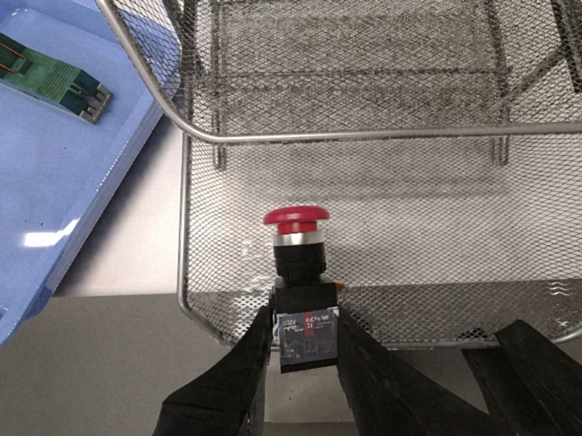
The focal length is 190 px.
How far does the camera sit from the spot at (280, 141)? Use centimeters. It's about 8.7 centimeters away.
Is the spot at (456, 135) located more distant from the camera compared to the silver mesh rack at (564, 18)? No.
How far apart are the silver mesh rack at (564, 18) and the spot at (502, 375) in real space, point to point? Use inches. About 10.1 inches apart.
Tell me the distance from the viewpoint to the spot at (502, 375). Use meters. It's about 0.134 meters away.
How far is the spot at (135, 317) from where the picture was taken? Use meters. Maybe 0.912 meters.
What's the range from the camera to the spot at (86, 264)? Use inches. The camera is 7.1 inches from the spot at (86, 264).
